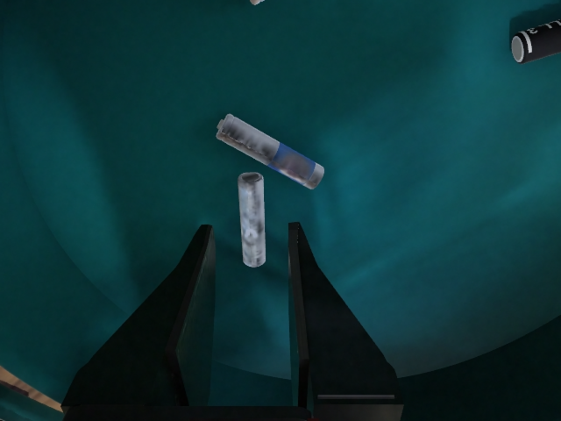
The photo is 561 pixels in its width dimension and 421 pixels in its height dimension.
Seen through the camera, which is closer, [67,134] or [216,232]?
[67,134]

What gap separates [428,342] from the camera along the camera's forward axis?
0.23 meters

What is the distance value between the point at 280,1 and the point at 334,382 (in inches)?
4.60

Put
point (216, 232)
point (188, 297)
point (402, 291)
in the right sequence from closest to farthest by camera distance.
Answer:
point (188, 297) < point (216, 232) < point (402, 291)

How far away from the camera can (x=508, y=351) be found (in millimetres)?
236

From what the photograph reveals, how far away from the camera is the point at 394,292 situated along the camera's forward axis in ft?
0.70

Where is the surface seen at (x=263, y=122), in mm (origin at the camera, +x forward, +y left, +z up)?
(161, 7, 34)

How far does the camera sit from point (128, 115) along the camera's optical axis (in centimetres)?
15.7

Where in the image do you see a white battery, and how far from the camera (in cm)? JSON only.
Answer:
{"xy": [248, 203], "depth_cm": 17.0}

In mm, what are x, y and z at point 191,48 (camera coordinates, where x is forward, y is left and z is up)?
(145, 31, 56)

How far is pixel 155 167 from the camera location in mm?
170

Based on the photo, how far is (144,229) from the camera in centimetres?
18.6

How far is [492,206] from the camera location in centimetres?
18.7

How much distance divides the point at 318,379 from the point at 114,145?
0.12 m

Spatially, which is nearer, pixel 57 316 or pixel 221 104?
pixel 221 104

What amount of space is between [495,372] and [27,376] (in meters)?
0.24

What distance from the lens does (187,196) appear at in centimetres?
17.8
